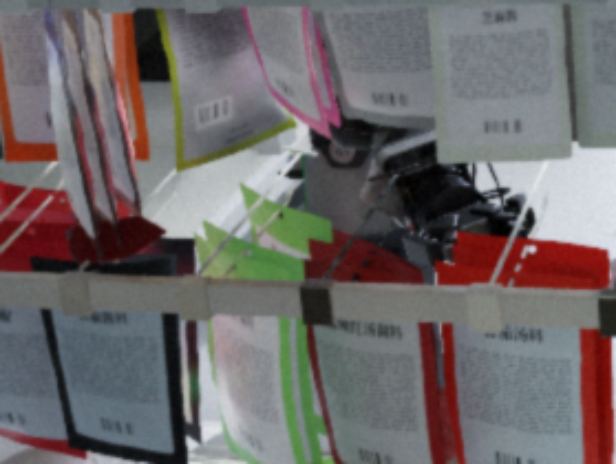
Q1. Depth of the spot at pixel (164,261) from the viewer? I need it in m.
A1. Somewhere near 1.68 meters.

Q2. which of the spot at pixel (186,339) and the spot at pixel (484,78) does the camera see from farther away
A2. The spot at pixel (186,339) is the more distant one.

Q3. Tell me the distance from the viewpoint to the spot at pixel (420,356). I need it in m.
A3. 1.63 meters.

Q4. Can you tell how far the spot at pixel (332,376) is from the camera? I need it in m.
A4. Around 1.70 meters.

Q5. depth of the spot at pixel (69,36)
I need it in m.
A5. The depth is 1.61 meters.

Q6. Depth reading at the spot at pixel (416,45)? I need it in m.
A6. Estimated at 1.56 meters.

